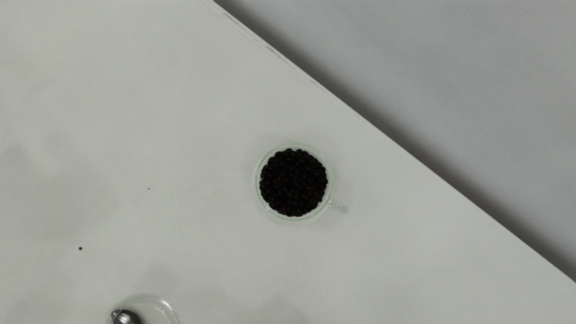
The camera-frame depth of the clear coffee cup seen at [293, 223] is 87.3 centimeters.
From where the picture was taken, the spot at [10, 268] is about 90.3 centimeters away.
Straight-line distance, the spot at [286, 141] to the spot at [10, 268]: 36.2 centimeters.
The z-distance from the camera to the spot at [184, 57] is 94.3 centimeters.
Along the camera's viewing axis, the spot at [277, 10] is 90.1 centimeters out.
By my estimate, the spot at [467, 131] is 81.3 centimeters from the camera.
